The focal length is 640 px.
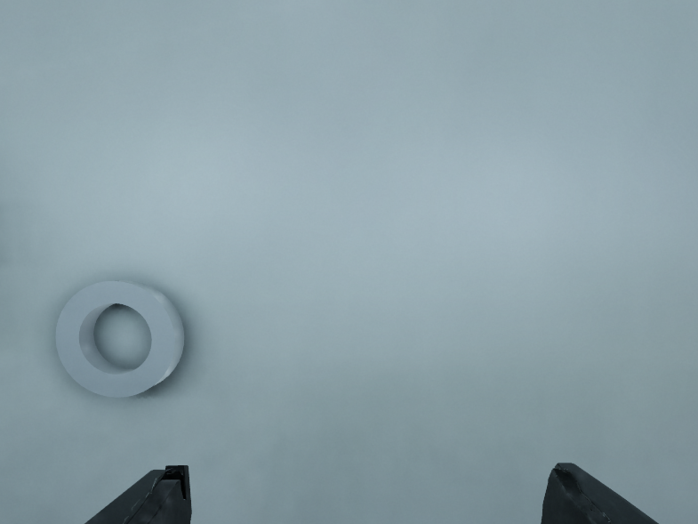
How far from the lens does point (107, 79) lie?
390 mm

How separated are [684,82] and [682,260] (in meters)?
0.113

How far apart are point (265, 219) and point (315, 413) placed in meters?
0.119

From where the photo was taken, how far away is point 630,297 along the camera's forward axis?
386mm

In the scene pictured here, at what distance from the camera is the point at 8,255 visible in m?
0.388

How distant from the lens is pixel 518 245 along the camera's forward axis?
38.7 cm

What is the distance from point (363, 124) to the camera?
38.9 cm

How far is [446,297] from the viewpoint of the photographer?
1.268 feet

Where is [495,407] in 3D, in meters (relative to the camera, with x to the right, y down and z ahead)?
(0.088, 0.085, 0.385)

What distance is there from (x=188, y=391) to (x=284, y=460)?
0.069 meters

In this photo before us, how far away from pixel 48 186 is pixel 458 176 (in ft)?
0.819

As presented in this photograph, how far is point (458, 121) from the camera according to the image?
1.275 feet

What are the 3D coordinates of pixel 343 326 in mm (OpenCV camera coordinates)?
(-3, 38, 386)

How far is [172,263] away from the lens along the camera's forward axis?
15.26 inches

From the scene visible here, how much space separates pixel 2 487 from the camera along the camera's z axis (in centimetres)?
38.5

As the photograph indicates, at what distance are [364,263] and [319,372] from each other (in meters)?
0.069

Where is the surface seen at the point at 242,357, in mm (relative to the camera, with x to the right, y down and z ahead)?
(-63, 55, 386)

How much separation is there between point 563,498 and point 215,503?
336 mm
